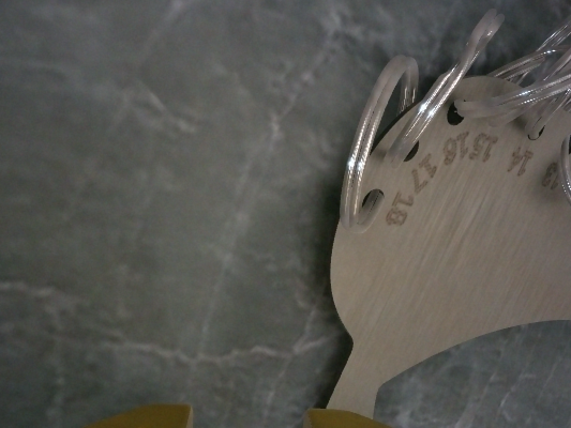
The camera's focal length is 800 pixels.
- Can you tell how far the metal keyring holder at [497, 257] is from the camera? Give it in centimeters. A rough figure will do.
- Estimated at 13 centimeters.
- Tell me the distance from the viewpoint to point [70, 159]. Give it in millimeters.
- It's about 85 millimeters away.
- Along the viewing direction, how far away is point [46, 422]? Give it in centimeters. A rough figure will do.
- Depth: 10 centimeters.
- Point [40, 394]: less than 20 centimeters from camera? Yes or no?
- yes
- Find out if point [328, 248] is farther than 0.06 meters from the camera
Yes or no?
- yes
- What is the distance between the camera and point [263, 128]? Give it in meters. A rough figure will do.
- I'd say 0.10 meters.
